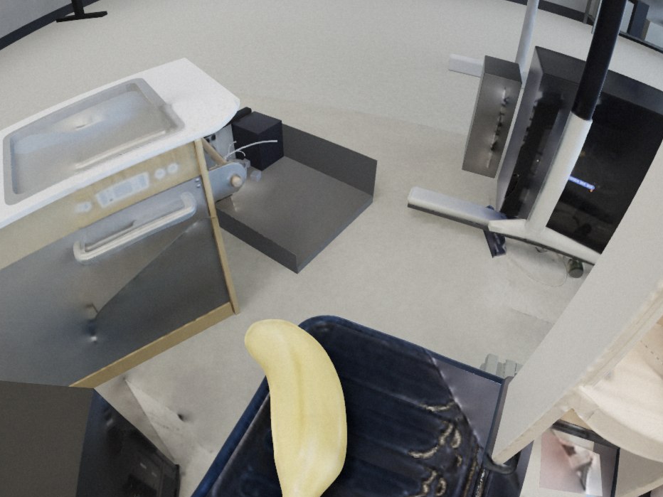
(1) Give the 3D distance separating the yellow banana at x=306, y=465 and pixel x=264, y=338. No need to be exact.
Solution: Approximately 6 cm.
(2) Give the 3D distance separating pixel x=114, y=264 and pixel x=315, y=485. No need to be exact.
Solution: Approximately 56 cm.
(3) Give the 3D distance separating pixel x=150, y=259 and pixel x=435, y=360. No need to be exact.
Solution: Approximately 55 cm.
(4) Give the 3D distance separating pixel x=149, y=257 and pixel x=313, y=362. No need to be exact.
Solution: Approximately 54 cm.
(5) Distance of the yellow banana at x=306, y=465 from the lens? No need to be exact.
Solution: Approximately 14 cm.
